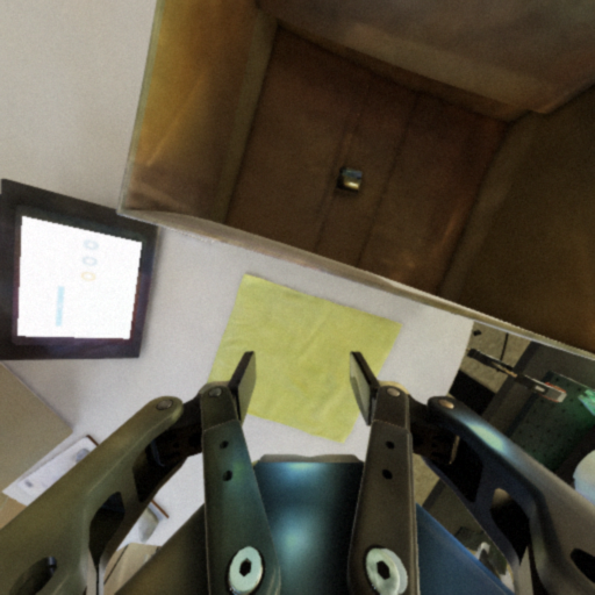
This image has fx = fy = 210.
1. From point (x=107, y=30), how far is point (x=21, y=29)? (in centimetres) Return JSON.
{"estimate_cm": 14.9}
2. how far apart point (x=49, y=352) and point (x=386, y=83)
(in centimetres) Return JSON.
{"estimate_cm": 78.5}
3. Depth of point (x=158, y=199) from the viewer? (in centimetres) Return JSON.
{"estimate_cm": 21.8}
